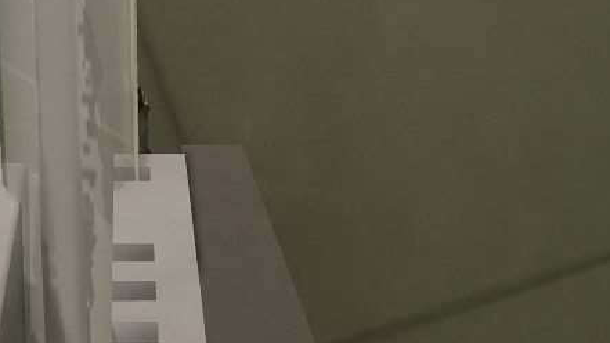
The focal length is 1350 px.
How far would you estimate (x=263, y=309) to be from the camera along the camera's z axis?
60 millimetres

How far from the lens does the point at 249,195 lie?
0.235ft

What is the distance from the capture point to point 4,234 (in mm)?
66

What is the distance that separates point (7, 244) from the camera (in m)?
0.065

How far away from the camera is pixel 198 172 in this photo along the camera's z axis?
0.244 ft

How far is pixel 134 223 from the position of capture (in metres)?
0.067
